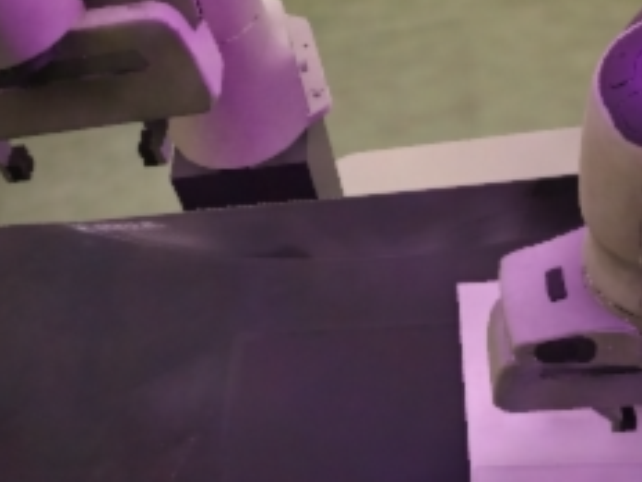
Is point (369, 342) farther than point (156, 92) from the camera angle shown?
Yes

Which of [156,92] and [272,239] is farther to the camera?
[272,239]

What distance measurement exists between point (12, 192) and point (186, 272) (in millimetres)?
1330

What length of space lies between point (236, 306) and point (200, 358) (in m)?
0.06

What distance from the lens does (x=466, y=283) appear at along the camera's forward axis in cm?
86.1

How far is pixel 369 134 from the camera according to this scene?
2.04 m

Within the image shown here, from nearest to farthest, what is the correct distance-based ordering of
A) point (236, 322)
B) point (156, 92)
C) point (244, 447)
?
point (156, 92), point (244, 447), point (236, 322)

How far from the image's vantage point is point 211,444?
0.82 meters

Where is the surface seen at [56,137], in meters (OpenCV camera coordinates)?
(-0.589, -0.231, 2.226)

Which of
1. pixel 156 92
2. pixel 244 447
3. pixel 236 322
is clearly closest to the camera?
pixel 156 92

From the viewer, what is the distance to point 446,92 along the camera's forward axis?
2.07 m

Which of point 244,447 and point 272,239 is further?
point 272,239

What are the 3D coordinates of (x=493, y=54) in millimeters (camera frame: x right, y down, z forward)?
(344, -378, 2118)

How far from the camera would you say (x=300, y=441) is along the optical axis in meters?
0.80

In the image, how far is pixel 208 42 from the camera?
0.55 metres

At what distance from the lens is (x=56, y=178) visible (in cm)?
214.0

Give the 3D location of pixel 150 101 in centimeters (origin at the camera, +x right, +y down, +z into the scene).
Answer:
(-9.3, -7.7, 55.1)

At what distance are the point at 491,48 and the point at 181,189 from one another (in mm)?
1249

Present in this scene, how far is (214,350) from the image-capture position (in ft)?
2.86

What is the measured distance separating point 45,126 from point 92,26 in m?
0.08

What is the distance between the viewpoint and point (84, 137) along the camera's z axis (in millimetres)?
2208

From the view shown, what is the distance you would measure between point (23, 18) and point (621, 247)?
0.31m

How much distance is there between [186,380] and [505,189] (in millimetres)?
324
